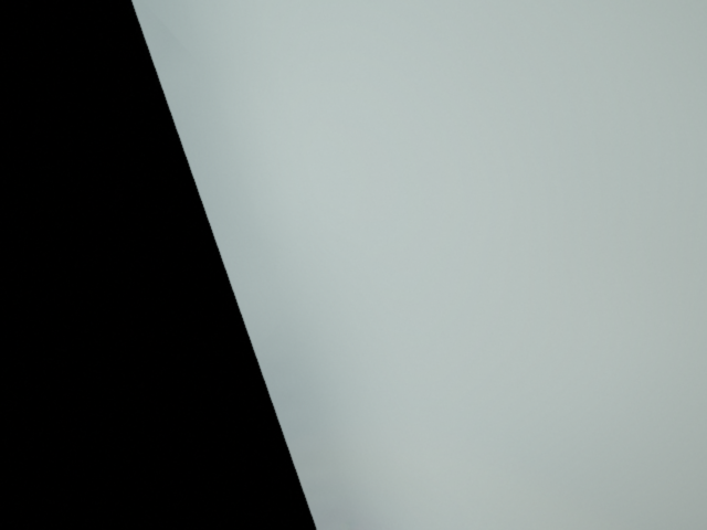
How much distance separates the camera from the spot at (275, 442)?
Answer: 2.03 metres
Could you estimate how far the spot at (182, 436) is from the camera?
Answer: 2.03 metres
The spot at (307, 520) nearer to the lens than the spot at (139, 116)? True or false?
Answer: false
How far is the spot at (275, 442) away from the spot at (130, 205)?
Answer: 0.38 metres
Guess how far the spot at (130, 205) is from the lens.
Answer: 1.84 metres
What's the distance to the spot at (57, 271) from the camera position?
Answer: 1.89 metres
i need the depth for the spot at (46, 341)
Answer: 1.95 metres
